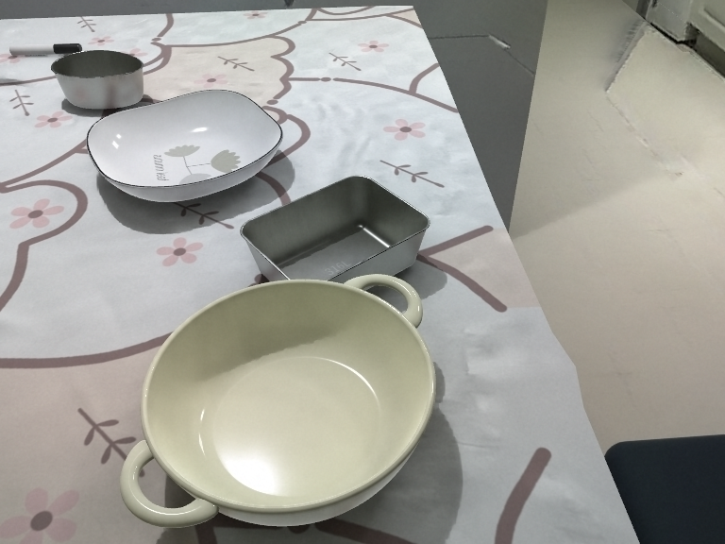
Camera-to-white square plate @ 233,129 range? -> 70.0 centimeters
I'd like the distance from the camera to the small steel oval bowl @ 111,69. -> 80.3 centimeters
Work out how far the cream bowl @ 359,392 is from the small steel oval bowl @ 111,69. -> 60.0 centimeters
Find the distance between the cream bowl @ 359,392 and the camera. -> 42.7 centimeters
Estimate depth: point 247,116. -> 69.5 centimeters
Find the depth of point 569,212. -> 186.8 centimeters
